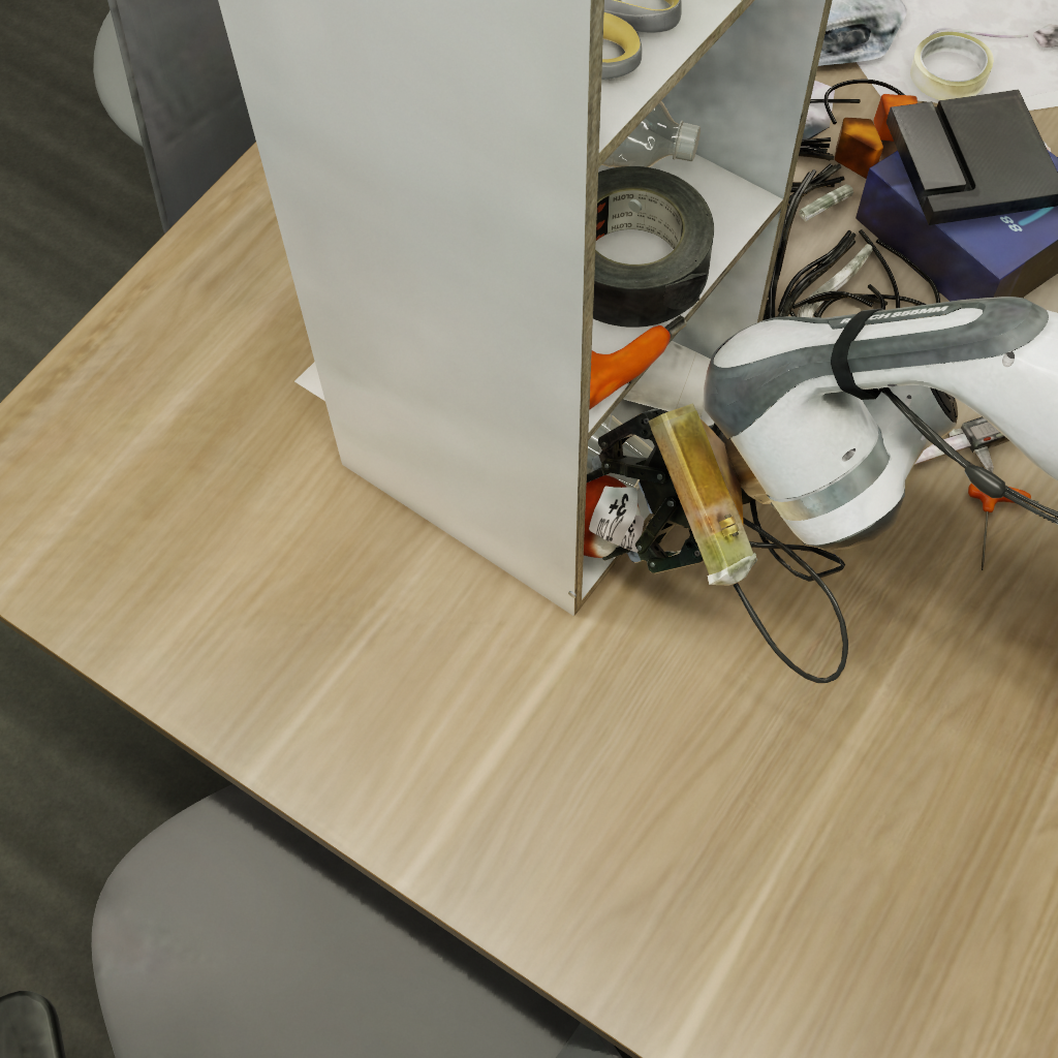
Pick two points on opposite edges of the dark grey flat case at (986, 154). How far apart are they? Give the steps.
Real size ≈ 15.1 cm
Edges: (904, 166), (1045, 146)
Apparent size = √((1045 − 904)² + (166 − 146)²) = 142 px
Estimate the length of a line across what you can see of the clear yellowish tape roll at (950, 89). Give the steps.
Real size ≈ 9.0 cm
Edges: (914, 54), (987, 78)
Apparent size = √((987 − 914)² + (78 − 54)²) = 77 px
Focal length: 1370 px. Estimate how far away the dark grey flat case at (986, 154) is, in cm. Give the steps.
Distance from the camera = focal length × real size / apparent size = 1370 × 15.1 / 142 = 145.7 cm
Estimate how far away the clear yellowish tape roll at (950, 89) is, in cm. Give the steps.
Distance from the camera = focal length × real size / apparent size = 1370 × 9.0 / 77 = 160.1 cm
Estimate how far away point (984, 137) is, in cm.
146.2
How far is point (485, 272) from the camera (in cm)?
93.7
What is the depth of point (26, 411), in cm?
144.1
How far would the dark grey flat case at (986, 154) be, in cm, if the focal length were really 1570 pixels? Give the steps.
Distance from the camera = focal length × real size / apparent size = 1570 × 15.1 / 142 = 167.0 cm
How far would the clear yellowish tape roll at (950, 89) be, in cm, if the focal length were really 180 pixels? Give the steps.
Distance from the camera = focal length × real size / apparent size = 180 × 9.0 / 77 = 21.0 cm
